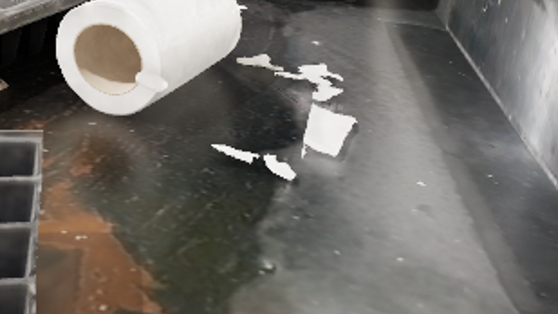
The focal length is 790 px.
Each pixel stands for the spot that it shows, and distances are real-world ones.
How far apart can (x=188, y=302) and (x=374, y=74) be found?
296 mm

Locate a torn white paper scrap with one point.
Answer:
(333, 136)

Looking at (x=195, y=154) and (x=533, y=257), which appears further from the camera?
(x=195, y=154)

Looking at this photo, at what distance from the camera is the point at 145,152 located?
40.1 cm

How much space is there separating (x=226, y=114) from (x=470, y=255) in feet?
0.556

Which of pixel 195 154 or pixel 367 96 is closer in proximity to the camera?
pixel 195 154

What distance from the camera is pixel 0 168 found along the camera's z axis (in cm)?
29.1

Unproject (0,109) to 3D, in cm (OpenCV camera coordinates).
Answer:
(-14.7, -2.5, 42.3)

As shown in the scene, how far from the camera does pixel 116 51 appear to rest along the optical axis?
0.462 m

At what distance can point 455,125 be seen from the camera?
490 mm

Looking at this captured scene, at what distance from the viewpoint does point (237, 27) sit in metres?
0.493

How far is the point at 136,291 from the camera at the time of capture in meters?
0.300

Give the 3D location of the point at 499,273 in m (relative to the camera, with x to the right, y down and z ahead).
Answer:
(0.097, 0.051, 0.344)

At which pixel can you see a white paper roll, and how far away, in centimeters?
(194, 24), 44.4 centimeters

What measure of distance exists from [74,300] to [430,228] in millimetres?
168

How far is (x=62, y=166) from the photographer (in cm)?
37.7

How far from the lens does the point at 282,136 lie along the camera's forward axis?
44.1 cm

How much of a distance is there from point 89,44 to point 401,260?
0.213m

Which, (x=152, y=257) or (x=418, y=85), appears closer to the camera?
(x=152, y=257)
